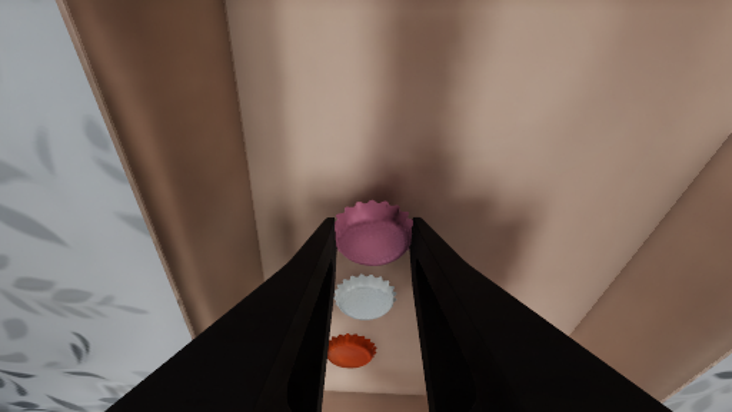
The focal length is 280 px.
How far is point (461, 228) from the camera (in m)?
0.12
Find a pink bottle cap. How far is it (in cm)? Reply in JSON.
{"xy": [378, 245], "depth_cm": 10.1}
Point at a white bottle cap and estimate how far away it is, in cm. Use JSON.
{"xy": [360, 301], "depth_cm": 13.5}
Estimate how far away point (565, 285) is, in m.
0.14
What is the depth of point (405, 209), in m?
0.11
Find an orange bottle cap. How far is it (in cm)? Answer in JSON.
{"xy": [355, 348], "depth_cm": 15.7}
